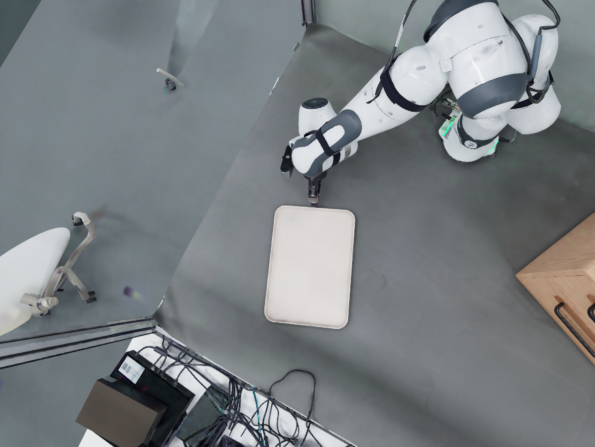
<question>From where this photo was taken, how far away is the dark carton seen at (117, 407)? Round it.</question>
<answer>4 feet.</answer>
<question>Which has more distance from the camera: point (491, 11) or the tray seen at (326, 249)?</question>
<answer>The tray seen at (326, 249).</answer>
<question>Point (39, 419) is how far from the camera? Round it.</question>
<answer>7 feet.</answer>
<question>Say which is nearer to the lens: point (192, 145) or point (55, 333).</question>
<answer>Point (55, 333).</answer>
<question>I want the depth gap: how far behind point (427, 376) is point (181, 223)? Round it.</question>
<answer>3 feet.</answer>
